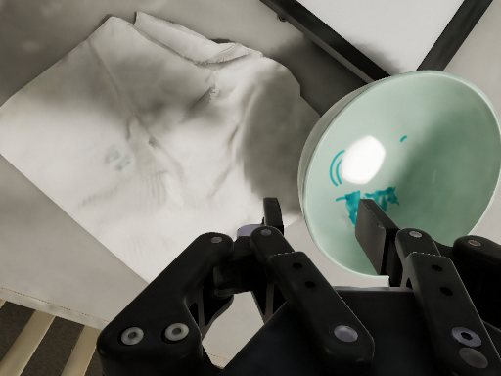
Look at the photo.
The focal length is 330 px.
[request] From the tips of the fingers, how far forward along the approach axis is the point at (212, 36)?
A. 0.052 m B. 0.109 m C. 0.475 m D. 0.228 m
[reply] B. 0.109 m
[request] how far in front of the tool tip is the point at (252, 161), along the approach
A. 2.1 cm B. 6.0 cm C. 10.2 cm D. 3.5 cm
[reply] C. 10.2 cm
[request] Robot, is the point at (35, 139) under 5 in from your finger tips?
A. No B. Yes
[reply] A. No
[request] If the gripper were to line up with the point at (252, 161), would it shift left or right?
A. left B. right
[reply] A. left
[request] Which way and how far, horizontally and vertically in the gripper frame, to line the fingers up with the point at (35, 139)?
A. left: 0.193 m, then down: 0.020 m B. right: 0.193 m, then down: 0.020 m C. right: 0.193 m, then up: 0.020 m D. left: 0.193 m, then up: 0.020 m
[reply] D. left: 0.193 m, then up: 0.020 m
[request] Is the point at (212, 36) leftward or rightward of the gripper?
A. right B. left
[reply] B. left
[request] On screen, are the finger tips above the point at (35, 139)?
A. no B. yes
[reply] A. no
